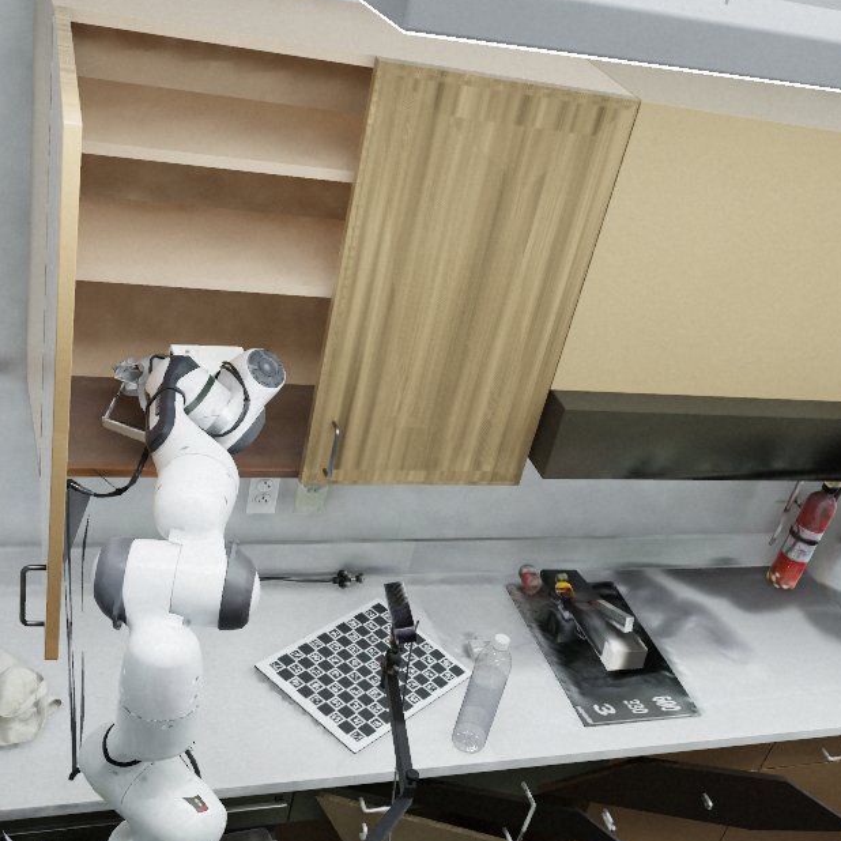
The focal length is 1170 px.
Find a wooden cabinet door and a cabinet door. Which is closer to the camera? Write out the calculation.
Wooden cabinet door: pixel (71, 117), depth ≈ 124.0 cm
Cabinet door: pixel (525, 176), depth ≈ 193.1 cm
Compare the depths: 124.0 < 193.1
Closer to the camera: wooden cabinet door
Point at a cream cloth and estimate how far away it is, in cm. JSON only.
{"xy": [7, 693], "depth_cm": 216.7}
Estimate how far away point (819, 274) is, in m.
2.266
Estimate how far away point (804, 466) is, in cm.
249.1
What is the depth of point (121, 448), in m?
2.103
